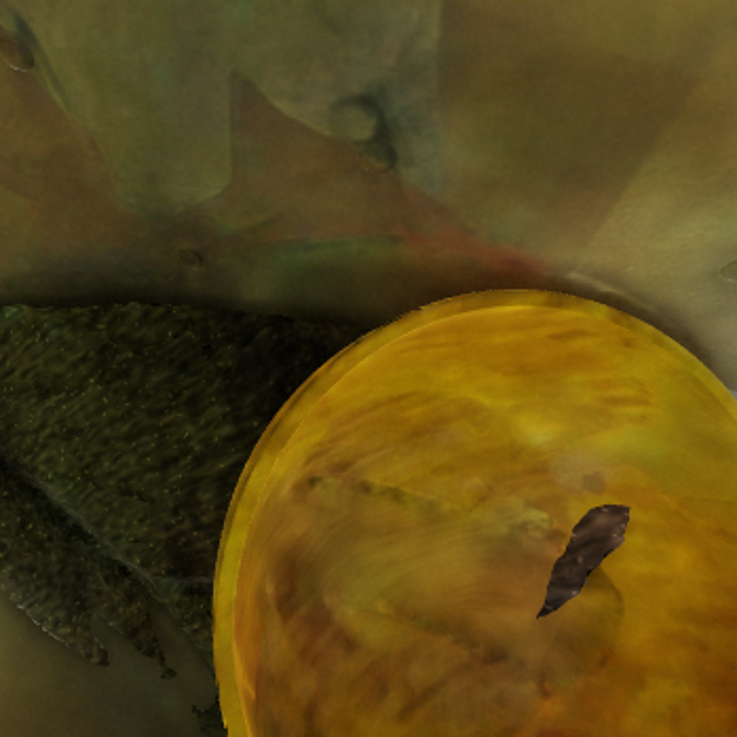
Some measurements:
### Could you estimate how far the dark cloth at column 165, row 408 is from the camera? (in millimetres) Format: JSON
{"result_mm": 353}

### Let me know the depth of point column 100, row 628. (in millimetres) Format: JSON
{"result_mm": 387}

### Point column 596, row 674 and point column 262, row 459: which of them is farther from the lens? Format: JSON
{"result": "point column 596, row 674"}

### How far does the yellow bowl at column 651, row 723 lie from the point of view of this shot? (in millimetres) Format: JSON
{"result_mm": 365}

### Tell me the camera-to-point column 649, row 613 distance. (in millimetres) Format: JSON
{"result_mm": 390}

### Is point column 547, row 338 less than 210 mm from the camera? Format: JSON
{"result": false}

